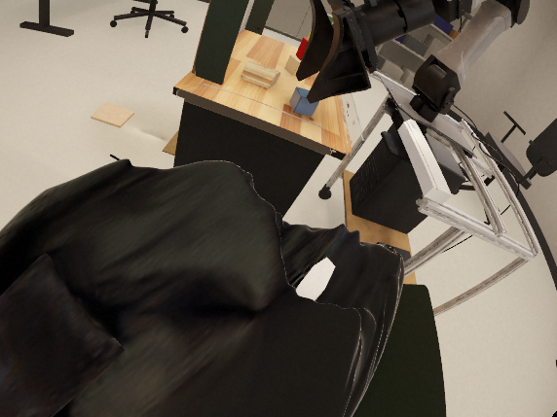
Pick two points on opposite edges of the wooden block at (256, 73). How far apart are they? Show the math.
True size ≈ 5.4 cm
Opposite edges: (243, 68), (276, 81)
Size in the image = √((276 - 243)² + (81 - 68)²) = 35 px
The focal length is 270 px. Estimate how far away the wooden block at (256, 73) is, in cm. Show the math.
Distance = focal length · true size / size in the image = 270 · 5.4 / 35 = 41.7 cm
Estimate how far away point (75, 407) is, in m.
0.088
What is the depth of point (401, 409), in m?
0.159
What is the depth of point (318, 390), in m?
0.127
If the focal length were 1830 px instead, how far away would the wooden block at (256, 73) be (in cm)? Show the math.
Distance = focal length · true size / size in the image = 1830 · 5.4 / 35 = 282.3 cm
